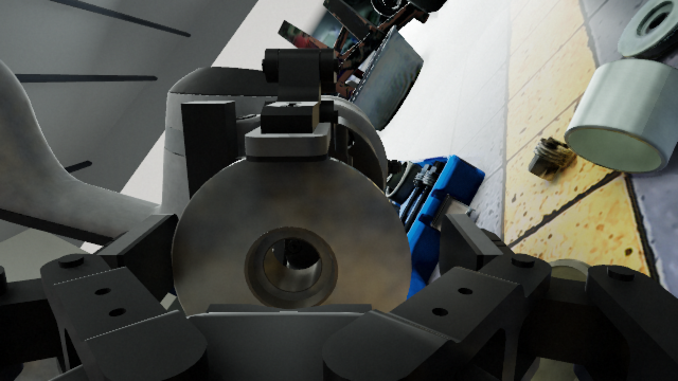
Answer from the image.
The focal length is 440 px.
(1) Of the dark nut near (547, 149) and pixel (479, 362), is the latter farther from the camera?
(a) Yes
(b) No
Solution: (b) No
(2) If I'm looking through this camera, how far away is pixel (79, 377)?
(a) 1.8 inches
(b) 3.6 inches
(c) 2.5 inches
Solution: (c) 2.5 inches
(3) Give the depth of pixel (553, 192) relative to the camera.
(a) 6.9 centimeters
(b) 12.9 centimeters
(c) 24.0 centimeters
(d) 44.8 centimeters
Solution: (d) 44.8 centimeters
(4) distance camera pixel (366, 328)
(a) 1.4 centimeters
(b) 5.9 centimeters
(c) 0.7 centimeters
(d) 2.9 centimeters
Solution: (b) 5.9 centimeters
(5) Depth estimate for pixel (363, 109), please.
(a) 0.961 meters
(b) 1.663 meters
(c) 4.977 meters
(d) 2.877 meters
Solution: (b) 1.663 meters
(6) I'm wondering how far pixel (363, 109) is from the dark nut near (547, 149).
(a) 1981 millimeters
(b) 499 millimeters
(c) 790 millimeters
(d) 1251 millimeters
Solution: (d) 1251 millimeters
